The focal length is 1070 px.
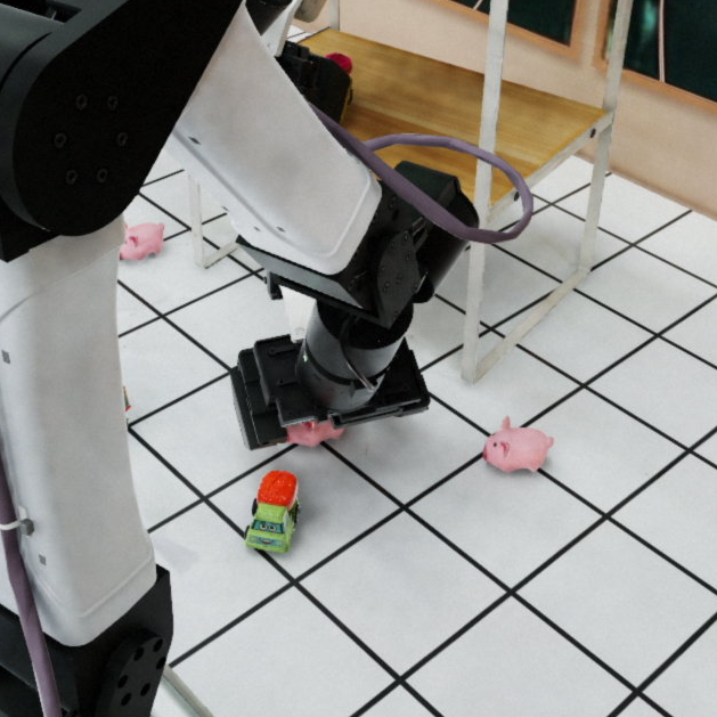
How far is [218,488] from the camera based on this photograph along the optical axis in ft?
2.51

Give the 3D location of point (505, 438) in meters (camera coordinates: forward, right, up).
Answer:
(0.770, 0.106, -0.057)

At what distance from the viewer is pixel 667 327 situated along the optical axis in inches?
36.20

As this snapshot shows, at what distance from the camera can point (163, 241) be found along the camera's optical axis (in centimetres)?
101.6

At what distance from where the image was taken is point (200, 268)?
0.98m

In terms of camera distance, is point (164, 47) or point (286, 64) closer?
point (164, 47)

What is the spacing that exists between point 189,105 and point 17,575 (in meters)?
0.20

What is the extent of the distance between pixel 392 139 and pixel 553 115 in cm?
23.9

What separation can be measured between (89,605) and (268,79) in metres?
0.23

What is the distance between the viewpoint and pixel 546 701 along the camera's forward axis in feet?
2.08

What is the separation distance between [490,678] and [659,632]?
0.376 feet

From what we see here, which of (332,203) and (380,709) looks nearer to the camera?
(332,203)

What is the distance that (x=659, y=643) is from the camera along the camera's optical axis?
666 mm

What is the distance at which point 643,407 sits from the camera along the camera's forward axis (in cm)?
83.8

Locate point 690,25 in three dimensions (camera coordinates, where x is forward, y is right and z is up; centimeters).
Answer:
(100.0, 30.9, 31.0)

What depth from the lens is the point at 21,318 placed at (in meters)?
0.36

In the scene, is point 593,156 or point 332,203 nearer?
point 332,203
